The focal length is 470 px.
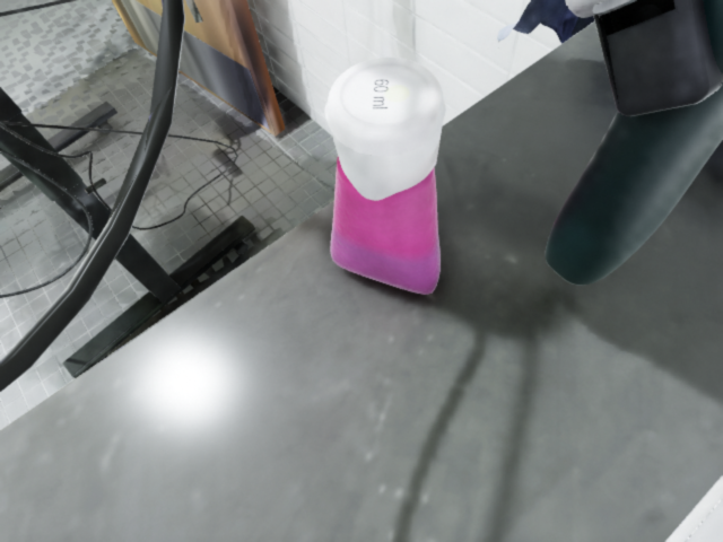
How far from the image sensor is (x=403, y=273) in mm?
211

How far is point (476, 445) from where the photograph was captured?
0.20 m

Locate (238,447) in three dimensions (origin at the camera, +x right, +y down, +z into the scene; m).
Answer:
(-0.052, 0.076, 0.203)

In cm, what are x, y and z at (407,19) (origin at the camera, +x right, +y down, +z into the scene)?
(8.7, -47.9, 90.4)

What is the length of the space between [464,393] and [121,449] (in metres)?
0.15

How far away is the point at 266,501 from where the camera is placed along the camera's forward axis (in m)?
0.19

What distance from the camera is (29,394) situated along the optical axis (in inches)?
47.01

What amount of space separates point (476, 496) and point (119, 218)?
163 millimetres

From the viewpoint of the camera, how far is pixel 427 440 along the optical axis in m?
0.20

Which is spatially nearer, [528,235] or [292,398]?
[292,398]

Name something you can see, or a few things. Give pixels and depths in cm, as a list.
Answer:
- pink bottle [369,112]: 15.0 cm

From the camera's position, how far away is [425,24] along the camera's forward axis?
87.2cm

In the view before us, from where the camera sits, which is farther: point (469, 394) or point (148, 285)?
point (148, 285)

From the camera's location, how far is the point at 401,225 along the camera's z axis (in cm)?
18.4

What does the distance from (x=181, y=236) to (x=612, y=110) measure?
1305mm

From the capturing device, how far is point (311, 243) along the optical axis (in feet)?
0.82

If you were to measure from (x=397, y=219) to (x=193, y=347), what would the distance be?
11.9 centimetres
